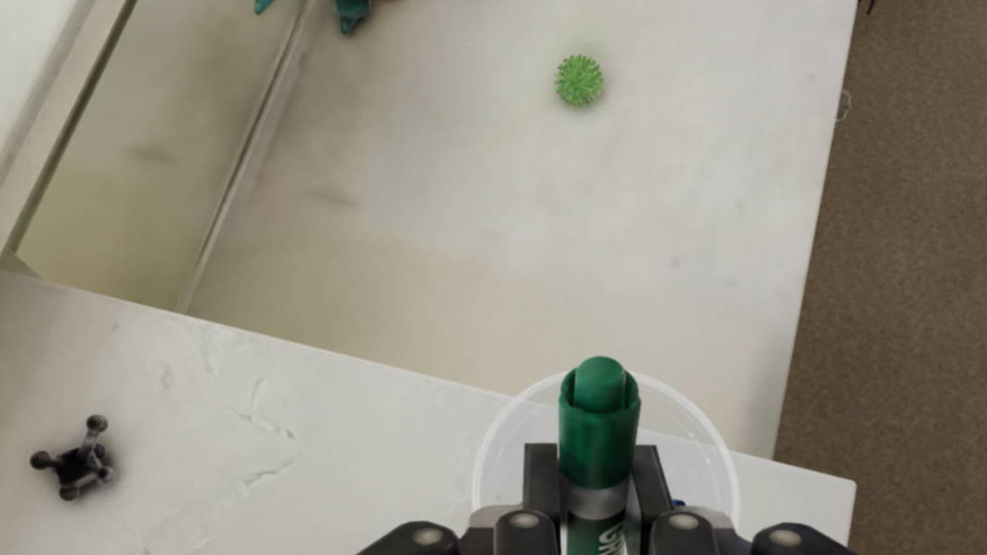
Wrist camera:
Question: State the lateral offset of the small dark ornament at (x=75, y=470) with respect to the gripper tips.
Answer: 9.0 inches to the left

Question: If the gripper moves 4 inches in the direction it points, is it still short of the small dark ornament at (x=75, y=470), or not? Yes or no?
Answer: Yes

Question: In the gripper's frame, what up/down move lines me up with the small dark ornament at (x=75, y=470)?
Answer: 3.5 inches down

